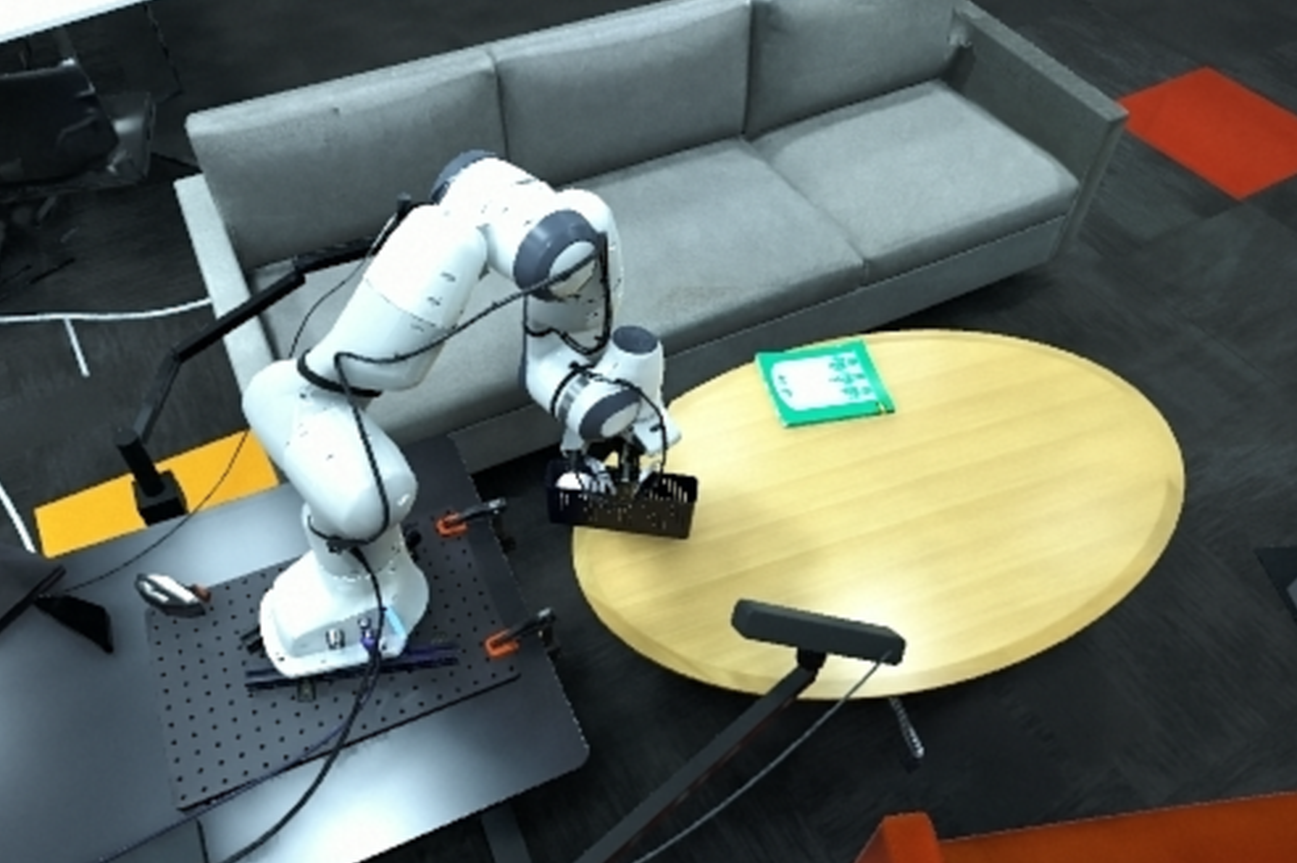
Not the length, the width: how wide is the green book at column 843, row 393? Looks like 23cm.
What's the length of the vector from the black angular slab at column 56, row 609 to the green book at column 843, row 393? Around 140cm.
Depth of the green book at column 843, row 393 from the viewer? It's 195cm away.
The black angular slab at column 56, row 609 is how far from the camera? 137cm, roughly.
